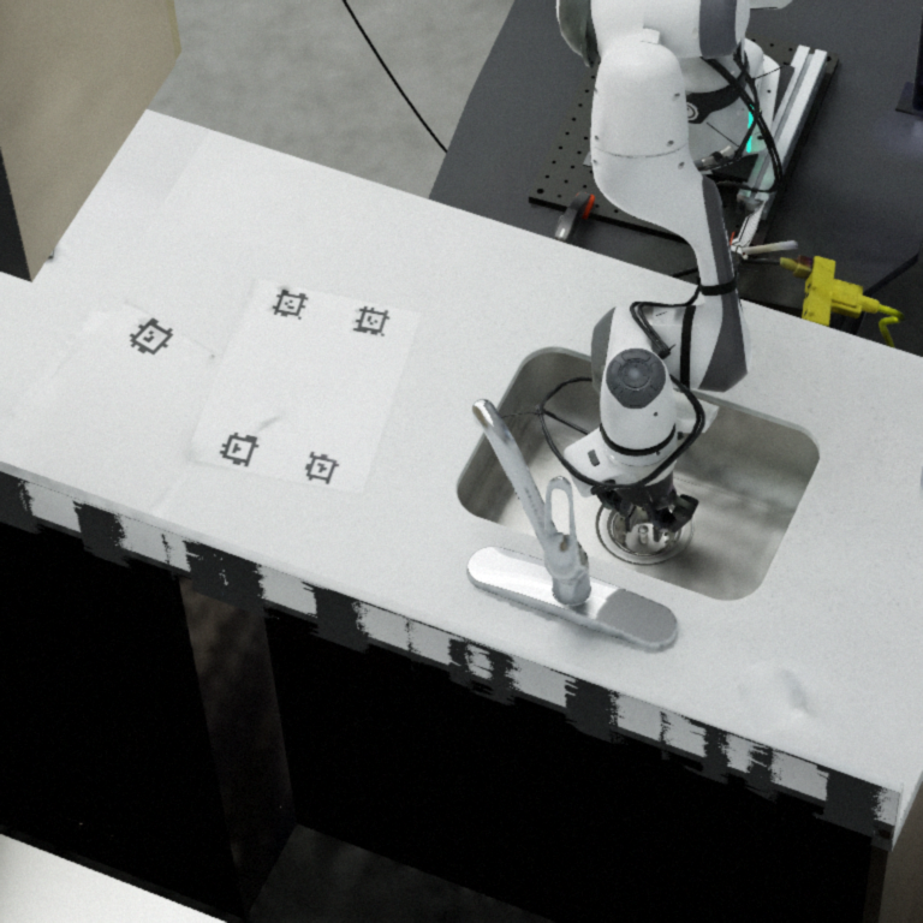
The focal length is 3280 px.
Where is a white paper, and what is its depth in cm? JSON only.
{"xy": [341, 363], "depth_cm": 394.6}
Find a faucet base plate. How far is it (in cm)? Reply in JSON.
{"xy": [649, 614], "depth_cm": 370.7}
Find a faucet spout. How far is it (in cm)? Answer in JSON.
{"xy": [510, 453], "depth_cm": 370.4}
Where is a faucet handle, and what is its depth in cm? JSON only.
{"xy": [558, 563], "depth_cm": 364.9}
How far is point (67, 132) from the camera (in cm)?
336.4
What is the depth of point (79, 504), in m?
3.729
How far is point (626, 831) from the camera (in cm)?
417.3
